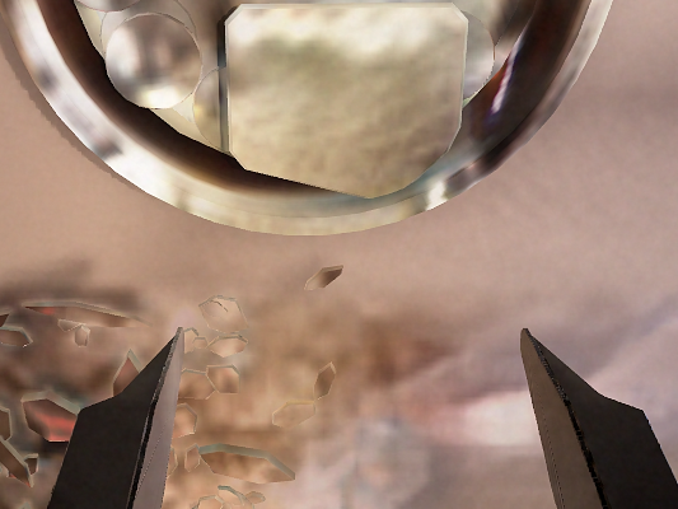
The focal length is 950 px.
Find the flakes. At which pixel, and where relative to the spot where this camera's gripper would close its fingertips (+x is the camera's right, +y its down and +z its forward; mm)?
(15, 461), offset (-109, 53, 127)

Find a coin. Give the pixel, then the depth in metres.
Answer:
(162, 61), 0.242 metres

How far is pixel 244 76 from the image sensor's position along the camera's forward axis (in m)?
0.24

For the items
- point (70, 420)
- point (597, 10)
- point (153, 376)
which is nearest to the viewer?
point (153, 376)

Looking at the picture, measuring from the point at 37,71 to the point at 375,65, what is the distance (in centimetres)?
8.3

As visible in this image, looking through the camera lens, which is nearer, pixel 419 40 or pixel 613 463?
pixel 613 463

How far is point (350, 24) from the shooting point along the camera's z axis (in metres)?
0.23

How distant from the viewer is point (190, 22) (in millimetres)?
240

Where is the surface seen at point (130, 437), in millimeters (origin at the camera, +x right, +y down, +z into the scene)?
(-31, 27, 143)

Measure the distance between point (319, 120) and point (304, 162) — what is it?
1.2 centimetres

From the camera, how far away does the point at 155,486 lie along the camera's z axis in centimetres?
15.0

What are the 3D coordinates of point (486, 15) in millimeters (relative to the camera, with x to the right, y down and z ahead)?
(37, -60, 243)

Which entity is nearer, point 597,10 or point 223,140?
point 597,10

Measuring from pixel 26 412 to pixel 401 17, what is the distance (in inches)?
6.86

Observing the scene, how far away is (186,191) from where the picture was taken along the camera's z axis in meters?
0.25

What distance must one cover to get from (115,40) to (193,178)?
0.04 meters

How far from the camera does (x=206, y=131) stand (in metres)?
0.25

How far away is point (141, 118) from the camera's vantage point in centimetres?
25.2

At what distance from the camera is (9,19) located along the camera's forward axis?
0.23 m
